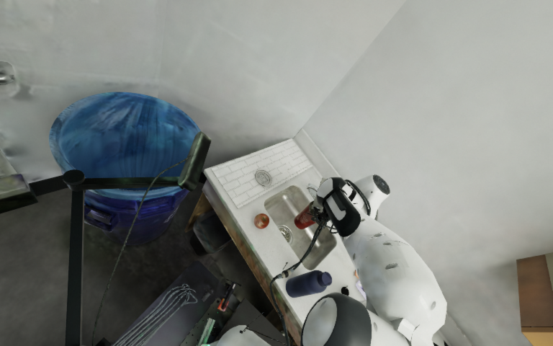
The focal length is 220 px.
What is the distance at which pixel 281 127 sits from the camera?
1355 millimetres

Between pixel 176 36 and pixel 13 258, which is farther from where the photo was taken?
pixel 13 258

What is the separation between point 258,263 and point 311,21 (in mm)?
1046

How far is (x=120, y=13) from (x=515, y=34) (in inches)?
53.16

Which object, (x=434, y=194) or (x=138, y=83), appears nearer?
(x=434, y=194)

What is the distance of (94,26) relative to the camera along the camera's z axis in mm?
839

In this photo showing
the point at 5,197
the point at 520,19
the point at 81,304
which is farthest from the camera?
the point at 5,197

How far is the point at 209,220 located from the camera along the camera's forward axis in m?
1.508

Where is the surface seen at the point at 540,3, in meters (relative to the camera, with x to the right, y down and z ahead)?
(0.743, -0.475, 0.625)

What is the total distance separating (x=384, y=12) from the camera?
0.855 metres

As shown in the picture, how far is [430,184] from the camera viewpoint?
3.145 feet

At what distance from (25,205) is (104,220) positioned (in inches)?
24.15

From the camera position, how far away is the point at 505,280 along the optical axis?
88.5 cm

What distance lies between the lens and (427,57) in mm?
830

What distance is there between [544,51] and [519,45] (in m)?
0.062

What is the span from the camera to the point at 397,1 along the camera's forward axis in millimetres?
824

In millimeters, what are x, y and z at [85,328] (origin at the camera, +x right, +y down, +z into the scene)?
(-1008, 818, 1170)
